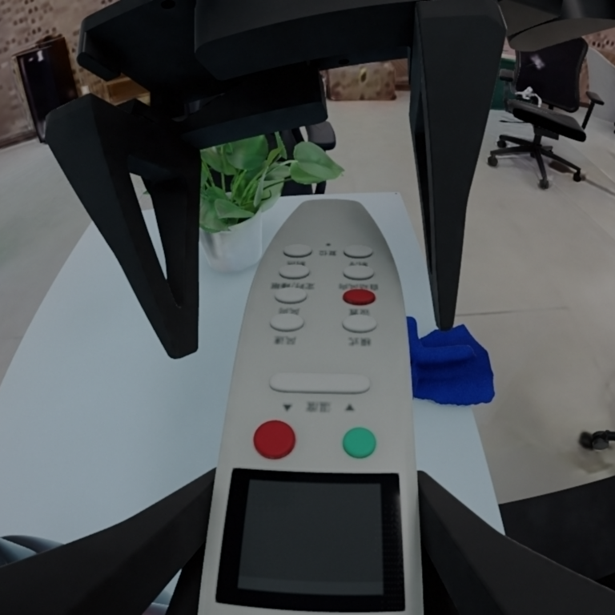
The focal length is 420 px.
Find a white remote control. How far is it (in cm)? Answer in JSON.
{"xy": [348, 512], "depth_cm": 6.7}
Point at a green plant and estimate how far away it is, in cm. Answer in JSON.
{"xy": [232, 222], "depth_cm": 52.6}
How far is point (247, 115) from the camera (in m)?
0.125
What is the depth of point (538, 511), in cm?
76.5
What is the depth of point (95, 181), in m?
0.090
